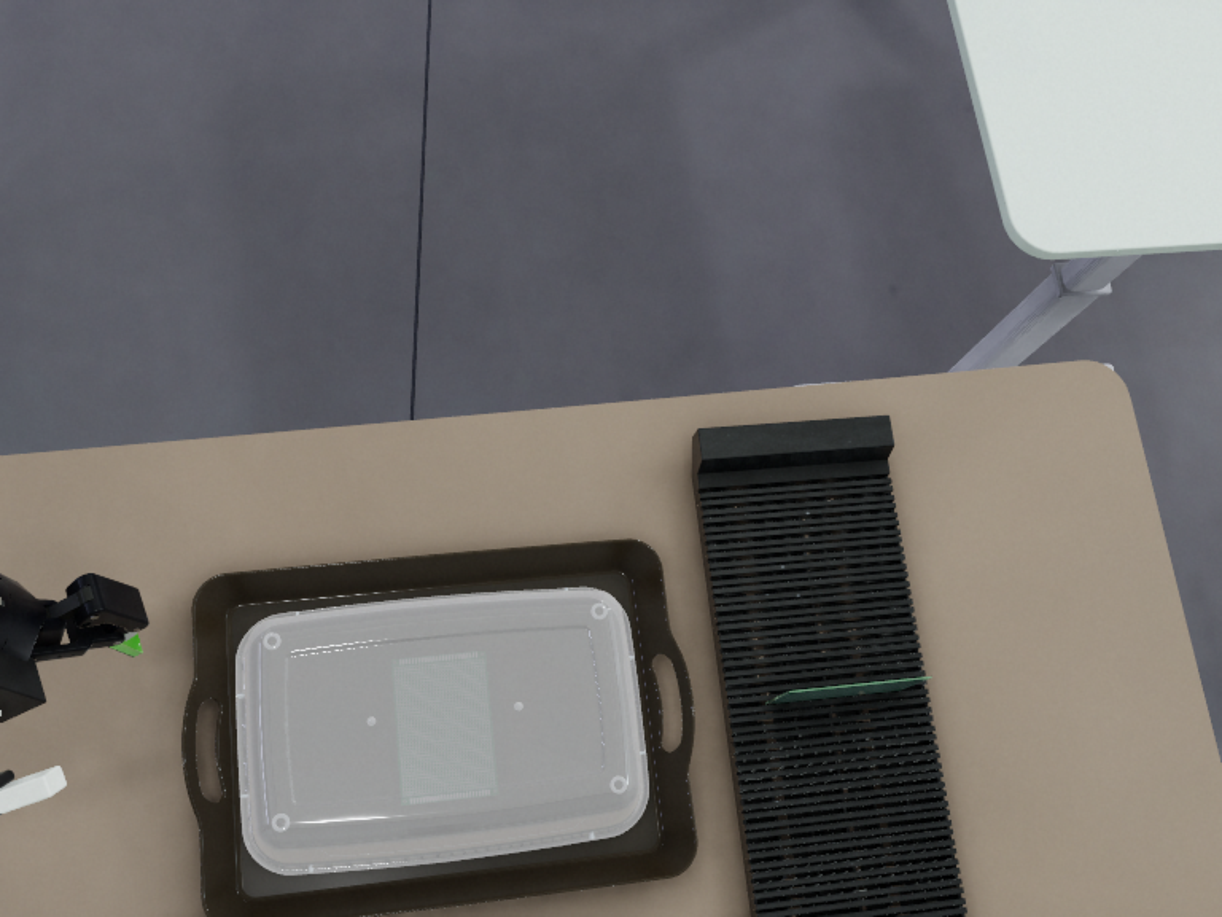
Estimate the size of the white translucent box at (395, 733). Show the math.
Real span ≈ 30.8 cm
Edge pixels: (237, 749), (641, 709)
Span in the image = √((641 − 237)² + (749 − 709)²) = 406 px
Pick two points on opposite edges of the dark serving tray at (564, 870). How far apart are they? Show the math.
Real span ≈ 28.4 cm
Edge pixels: (422, 555), (453, 905)
Span in the image = √((453 − 422)² + (905 − 555)²) = 351 px
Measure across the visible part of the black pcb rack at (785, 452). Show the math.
Real span ≈ 17.7 cm
Edge pixels: (720, 687), (919, 660)
Span in the image = √((919 − 720)² + (687 − 660)²) = 201 px
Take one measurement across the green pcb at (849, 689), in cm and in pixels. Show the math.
Real span ≈ 12.6 cm
Edge pixels: (775, 698), (921, 682)
Span in the image = √((921 − 775)² + (698 − 682)²) = 147 px
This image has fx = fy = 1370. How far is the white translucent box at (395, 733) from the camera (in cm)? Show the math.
Distance from the camera = focal length × real span / span in the image = 1370 × 30.8 / 406 = 103.9 cm
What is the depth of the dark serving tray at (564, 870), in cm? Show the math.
Distance from the camera = focal length × real span / span in the image = 1370 × 28.4 / 351 = 110.8 cm
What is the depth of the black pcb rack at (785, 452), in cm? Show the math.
Distance from the camera = focal length × real span / span in the image = 1370 × 17.7 / 201 = 120.6 cm
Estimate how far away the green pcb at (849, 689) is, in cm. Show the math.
Distance from the camera = focal length × real span / span in the image = 1370 × 12.6 / 147 = 117.4 cm
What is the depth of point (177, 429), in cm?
209.3
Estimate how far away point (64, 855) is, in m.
1.081
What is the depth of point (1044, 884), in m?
1.175
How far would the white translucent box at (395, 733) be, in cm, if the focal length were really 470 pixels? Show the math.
Distance from the camera = focal length × real span / span in the image = 470 × 30.8 / 406 = 35.7 cm
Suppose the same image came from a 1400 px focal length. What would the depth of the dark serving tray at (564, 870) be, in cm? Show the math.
Distance from the camera = focal length × real span / span in the image = 1400 × 28.4 / 351 = 113.3 cm
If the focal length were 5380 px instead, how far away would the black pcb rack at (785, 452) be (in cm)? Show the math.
Distance from the camera = focal length × real span / span in the image = 5380 × 17.7 / 201 = 473.8 cm
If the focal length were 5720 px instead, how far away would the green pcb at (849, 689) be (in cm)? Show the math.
Distance from the camera = focal length × real span / span in the image = 5720 × 12.6 / 147 = 490.3 cm
